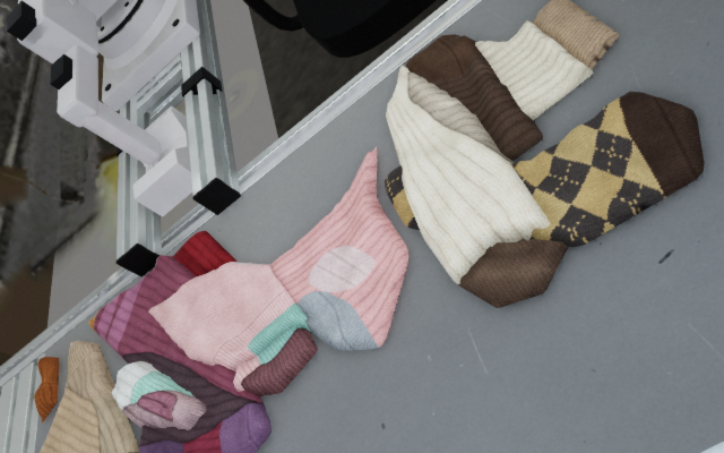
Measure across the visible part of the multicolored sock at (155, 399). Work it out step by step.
Real size ≈ 4.3 cm
Endpoints: (137, 424), (171, 379)
Size in the image = √((171 − 137)² + (424 − 379)²) = 56 px
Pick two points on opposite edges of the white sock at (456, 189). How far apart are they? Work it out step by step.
Real size ≈ 7.0 cm
Endpoints: (415, 216), (507, 157)
Size in the image = √((507 − 415)² + (216 − 157)²) = 109 px
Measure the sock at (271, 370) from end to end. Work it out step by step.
Real size ≈ 6.2 cm
Endpoints: (243, 390), (313, 341)
Size in the image = √((313 − 243)² + (390 − 341)²) = 85 px
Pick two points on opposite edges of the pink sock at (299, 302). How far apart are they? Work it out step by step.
Real size ≈ 17.2 cm
Endpoints: (211, 365), (398, 232)
Size in the image = √((398 − 211)² + (365 − 232)²) = 229 px
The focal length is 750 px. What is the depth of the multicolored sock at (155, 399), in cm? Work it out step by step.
Depth = focal length × real size ÷ size in the image = 750 × 4.3 ÷ 56 = 57.6 cm
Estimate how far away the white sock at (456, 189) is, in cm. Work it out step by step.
Depth = focal length × real size ÷ size in the image = 750 × 7.0 ÷ 109 = 48.2 cm
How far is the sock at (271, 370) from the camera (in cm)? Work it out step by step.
Depth = focal length × real size ÷ size in the image = 750 × 6.2 ÷ 85 = 54.7 cm
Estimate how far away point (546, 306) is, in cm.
41.4
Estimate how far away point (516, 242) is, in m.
0.434
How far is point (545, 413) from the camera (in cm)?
38.4
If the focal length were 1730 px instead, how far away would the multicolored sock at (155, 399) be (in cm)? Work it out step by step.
Depth = focal length × real size ÷ size in the image = 1730 × 4.3 ÷ 56 = 132.8 cm
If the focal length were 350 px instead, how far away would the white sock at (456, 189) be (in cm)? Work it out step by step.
Depth = focal length × real size ÷ size in the image = 350 × 7.0 ÷ 109 = 22.5 cm
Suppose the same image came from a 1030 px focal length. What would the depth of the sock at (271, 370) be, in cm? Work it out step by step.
Depth = focal length × real size ÷ size in the image = 1030 × 6.2 ÷ 85 = 75.1 cm
